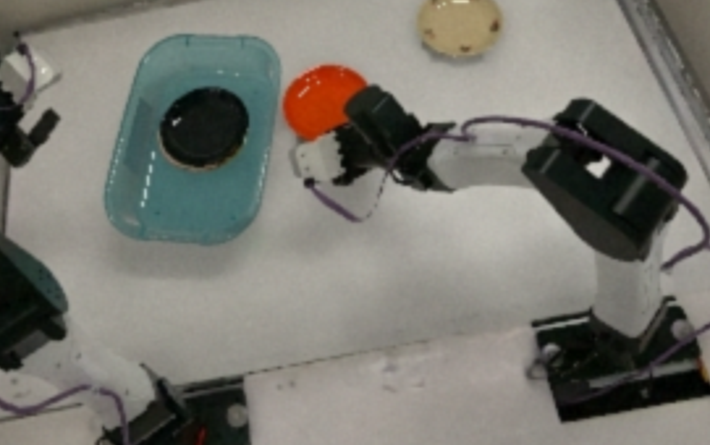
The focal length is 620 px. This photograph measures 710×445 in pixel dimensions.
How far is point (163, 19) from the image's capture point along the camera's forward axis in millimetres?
1128

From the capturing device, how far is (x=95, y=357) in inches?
26.01

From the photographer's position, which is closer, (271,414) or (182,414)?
(182,414)

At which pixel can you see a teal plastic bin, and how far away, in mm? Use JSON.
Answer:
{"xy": [161, 77], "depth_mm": 1043}

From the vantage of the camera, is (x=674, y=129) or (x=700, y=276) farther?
(x=674, y=129)

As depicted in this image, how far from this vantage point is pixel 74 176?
103.0 centimetres

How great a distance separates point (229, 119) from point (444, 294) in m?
0.442

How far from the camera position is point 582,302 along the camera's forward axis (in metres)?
0.927

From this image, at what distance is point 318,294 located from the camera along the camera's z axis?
37.31 inches

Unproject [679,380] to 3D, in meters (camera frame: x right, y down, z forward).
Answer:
(0.431, 0.203, 0.906)

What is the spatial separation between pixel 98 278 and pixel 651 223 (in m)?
0.782

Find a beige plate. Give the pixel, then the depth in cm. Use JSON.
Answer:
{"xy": [438, 22], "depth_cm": 108.5}

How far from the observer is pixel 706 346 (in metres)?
0.899

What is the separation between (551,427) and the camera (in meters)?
0.876

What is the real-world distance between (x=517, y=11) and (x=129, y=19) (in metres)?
0.726

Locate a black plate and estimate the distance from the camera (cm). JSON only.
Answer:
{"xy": [218, 124], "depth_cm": 101.2}

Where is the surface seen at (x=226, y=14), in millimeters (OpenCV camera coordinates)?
(-246, -399, 1123)

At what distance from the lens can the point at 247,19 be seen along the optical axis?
1.117m

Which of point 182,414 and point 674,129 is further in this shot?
point 674,129

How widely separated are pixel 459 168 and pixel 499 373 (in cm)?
34.0
